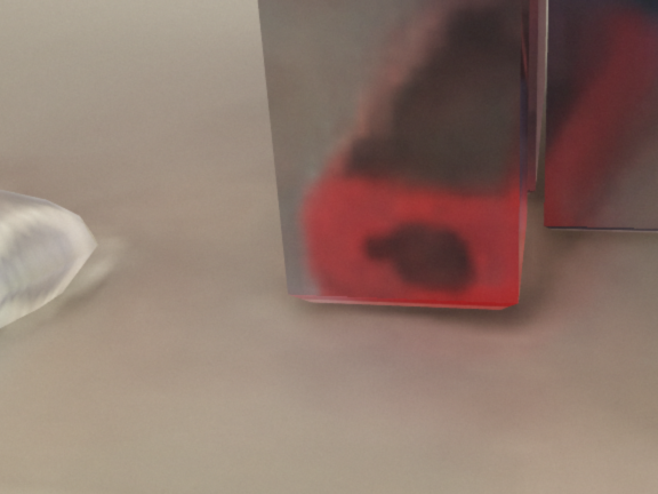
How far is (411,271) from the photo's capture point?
215 millimetres

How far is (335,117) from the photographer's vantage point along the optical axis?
20.3 centimetres

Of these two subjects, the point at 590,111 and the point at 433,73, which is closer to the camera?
the point at 433,73

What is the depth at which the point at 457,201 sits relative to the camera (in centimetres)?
20.6

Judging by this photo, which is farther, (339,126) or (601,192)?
(601,192)

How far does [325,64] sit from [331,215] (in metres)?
0.032

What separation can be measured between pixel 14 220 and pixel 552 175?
12.1 cm

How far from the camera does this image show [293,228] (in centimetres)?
21.6

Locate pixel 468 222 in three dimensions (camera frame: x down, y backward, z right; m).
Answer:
(-0.005, -0.207, 0.028)

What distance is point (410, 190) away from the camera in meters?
0.207

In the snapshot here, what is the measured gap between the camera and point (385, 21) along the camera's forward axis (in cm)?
19.3

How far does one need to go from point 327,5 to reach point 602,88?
0.073 m

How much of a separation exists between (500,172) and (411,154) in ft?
0.058

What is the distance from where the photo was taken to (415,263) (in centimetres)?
21.4

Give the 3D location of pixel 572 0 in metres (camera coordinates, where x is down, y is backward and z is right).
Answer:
(-0.053, -0.224, 0.053)

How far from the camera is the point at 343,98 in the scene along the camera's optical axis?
0.201 metres

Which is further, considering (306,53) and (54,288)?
(54,288)
